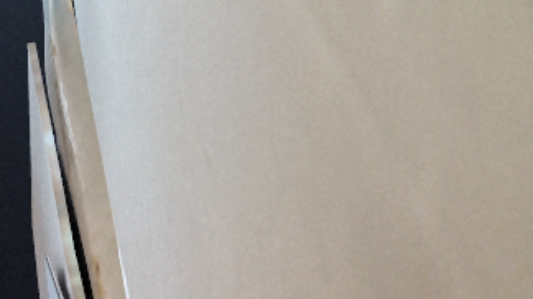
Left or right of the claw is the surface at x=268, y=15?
It's right for the surface at x=268, y=15.
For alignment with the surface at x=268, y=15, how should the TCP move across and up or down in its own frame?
It's 0.028 m to the right and 0.011 m down in the gripper's frame.
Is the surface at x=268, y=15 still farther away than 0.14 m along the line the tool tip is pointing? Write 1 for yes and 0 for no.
0
